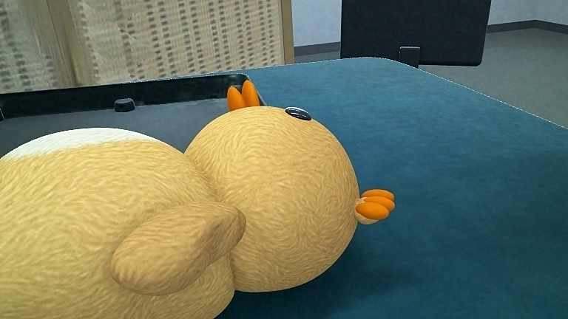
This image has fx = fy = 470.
How far do you reckon point (x=353, y=162) is from point (x=333, y=223)?
(a) 9.3 centimeters (b) 2.5 centimeters (c) 4.8 centimeters (d) 17.8 centimeters
(d) 17.8 centimeters
Tell me the distance from the viewpoint to point (x=353, y=162).
(a) 39.8 centimeters (b) 8.5 centimeters (c) 4.0 centimeters (d) 18.4 centimeters
(a) 39.8 centimeters
Find the distance between point (x=214, y=46) and the camera.
(a) 43.9 centimeters (b) 395.6 centimeters (c) 91.4 centimeters (d) 190.1 centimeters
(c) 91.4 centimeters
Which is closer: point (x=57, y=12), point (x=199, y=207)?
(a) point (x=57, y=12) (b) point (x=199, y=207)
(b) point (x=199, y=207)
Point (x=516, y=254) or point (x=333, y=223): which one is farther away from the camera?
(a) point (x=333, y=223) (b) point (x=516, y=254)
(b) point (x=516, y=254)
